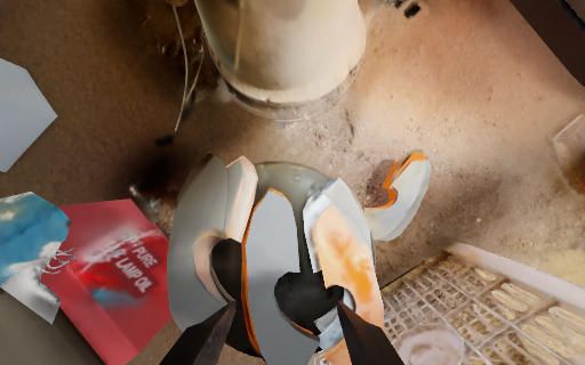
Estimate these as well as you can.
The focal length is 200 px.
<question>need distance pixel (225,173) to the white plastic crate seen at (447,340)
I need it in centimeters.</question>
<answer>~34.6 centimeters</answer>
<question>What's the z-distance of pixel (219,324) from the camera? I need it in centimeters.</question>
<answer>Roughly 9.4 centimeters.</answer>
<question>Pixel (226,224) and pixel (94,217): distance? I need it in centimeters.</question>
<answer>Best guess: 31.5 centimeters.</answer>
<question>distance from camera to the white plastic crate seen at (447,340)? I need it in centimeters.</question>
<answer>Roughly 25.6 centimeters.</answer>
